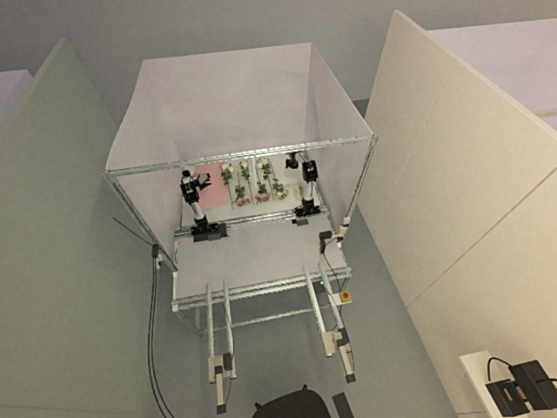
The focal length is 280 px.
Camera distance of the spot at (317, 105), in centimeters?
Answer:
Roughly 209 cm
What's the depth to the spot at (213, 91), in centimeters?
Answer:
Roughly 211 cm
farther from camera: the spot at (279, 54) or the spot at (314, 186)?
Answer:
The spot at (314, 186)
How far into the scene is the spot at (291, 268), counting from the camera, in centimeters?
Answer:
Roughly 191 cm
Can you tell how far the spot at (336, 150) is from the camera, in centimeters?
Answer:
Roughly 186 cm
